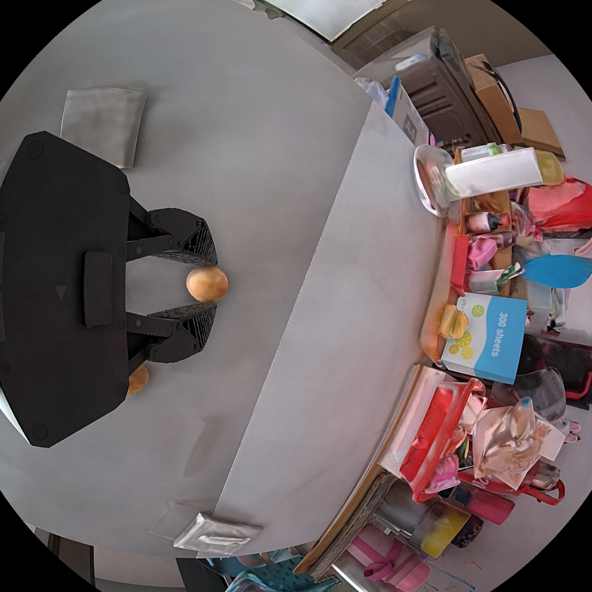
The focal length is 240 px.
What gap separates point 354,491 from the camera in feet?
1.11

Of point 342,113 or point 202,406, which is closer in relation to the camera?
point 202,406

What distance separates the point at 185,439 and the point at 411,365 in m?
0.37

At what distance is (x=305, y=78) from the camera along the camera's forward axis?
240 millimetres

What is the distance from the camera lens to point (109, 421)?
157 millimetres

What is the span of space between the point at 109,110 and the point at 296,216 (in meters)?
0.21

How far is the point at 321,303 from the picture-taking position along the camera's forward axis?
10.64 inches

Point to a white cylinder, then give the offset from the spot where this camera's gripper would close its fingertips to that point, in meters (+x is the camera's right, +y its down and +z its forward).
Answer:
(526, 174), offset (0.431, -0.181, 0.030)

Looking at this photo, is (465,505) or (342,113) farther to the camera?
(465,505)

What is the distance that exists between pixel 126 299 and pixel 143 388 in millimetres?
80

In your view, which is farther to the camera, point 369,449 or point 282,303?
point 369,449

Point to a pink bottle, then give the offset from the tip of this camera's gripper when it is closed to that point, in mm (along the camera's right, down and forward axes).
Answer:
(482, 500), offset (464, 442, 79)

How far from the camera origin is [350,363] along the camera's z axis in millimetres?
302

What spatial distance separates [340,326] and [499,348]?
10.59 inches

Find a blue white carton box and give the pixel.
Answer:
[497,350]

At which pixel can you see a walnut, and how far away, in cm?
(210, 278), 17.7 cm

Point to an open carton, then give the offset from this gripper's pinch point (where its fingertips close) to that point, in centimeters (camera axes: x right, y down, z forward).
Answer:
(505, 116), offset (74.7, -57.0, 22.5)

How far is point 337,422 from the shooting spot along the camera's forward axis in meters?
0.30

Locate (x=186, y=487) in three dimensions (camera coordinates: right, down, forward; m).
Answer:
(-0.123, 0.214, 0.193)

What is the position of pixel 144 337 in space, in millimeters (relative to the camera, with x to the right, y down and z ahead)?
(-77, 21, 105)

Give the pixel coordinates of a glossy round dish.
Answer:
(429, 156)

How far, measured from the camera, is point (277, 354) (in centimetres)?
24.5

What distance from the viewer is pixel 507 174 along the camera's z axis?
25.3 centimetres
